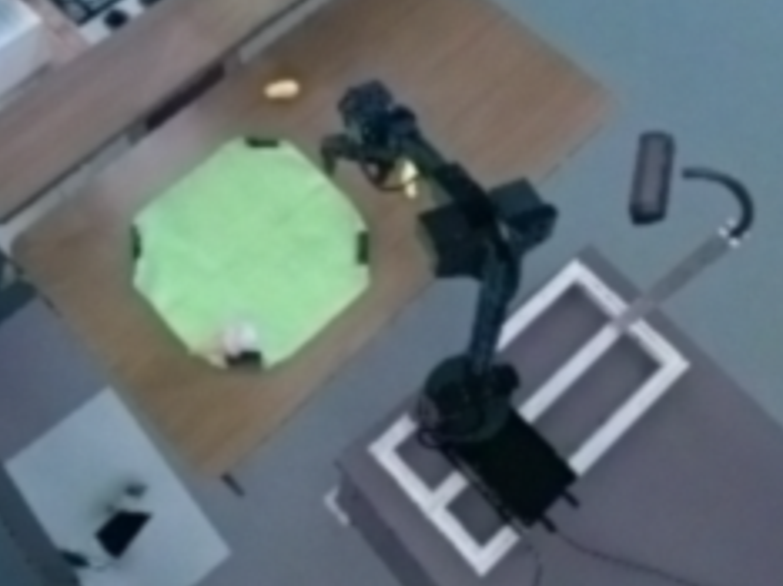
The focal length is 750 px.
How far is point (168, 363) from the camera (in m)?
0.950
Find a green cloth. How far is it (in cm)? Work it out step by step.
Position in the image: (279, 269)
Opposite edges: (167, 323), (332, 184)
Apparent span = √((332 - 167)² + (323 - 184)²) = 216 px
True span ≈ 29.2 cm
Distance from the camera = focal length × true span / apparent span = 750 × 29.2 / 216 = 101.4 cm
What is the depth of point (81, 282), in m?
0.990
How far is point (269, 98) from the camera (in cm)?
109.5
